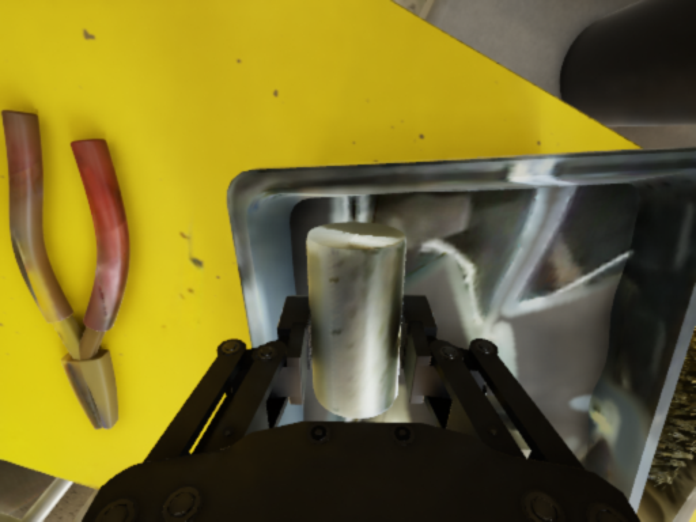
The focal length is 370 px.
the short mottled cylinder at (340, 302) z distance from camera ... 4.0 inches
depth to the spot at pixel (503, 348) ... 6.4 inches
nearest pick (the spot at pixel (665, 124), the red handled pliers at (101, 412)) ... The red handled pliers at (101, 412)
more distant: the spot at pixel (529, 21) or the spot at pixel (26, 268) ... The spot at pixel (529, 21)
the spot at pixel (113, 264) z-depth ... 8.2 inches
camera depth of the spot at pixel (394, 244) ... 4.0 inches
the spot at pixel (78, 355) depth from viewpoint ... 9.1 inches
